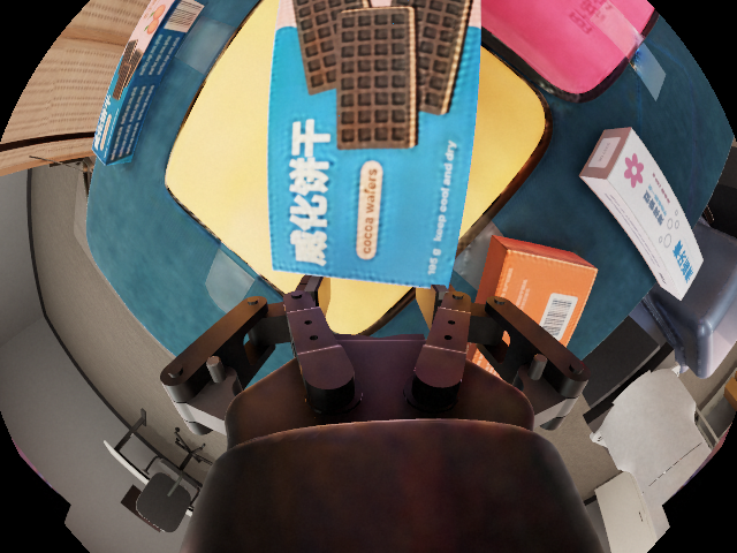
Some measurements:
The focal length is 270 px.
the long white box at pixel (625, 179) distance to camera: 130mm
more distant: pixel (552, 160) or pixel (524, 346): Pixel (552, 160)
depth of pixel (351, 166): 110mm
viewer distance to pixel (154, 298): 311mm
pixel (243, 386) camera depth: 90mm
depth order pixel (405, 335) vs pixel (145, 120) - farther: Pixel (145, 120)
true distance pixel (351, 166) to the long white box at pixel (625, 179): 207mm
